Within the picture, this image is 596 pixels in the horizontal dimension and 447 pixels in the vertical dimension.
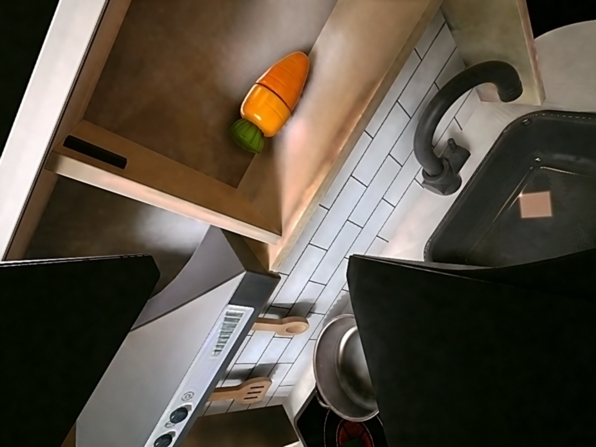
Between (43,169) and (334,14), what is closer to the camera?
(43,169)

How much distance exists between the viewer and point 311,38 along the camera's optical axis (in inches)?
9.35

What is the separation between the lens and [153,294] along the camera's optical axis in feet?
0.898

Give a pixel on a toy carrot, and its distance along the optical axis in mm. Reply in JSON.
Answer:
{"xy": [281, 77], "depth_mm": 206}

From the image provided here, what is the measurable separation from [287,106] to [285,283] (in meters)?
0.216

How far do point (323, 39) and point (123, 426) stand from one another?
344 millimetres

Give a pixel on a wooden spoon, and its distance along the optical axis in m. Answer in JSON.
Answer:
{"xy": [296, 327], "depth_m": 0.368}

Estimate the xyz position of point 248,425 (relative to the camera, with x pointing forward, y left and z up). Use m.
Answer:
(0.405, 0.075, -0.305)

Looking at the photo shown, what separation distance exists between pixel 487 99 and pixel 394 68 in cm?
30.4

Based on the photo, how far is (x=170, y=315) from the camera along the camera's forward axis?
0.182 m

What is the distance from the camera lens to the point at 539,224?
1.123ft

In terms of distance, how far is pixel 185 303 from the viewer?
0.180 metres

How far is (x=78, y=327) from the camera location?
0.226ft

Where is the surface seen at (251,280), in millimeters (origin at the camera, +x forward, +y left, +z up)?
(177, 31, -38)

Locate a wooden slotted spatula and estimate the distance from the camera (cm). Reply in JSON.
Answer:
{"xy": [247, 389], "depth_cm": 36.6}

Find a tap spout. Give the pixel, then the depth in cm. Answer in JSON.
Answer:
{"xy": [421, 148], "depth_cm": 30.7}

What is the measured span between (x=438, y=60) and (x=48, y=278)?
1.283ft

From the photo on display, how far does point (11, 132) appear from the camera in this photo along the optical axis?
0.095 m

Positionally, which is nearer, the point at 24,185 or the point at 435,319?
the point at 435,319

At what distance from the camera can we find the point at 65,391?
66 mm

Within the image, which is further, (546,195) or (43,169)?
(546,195)
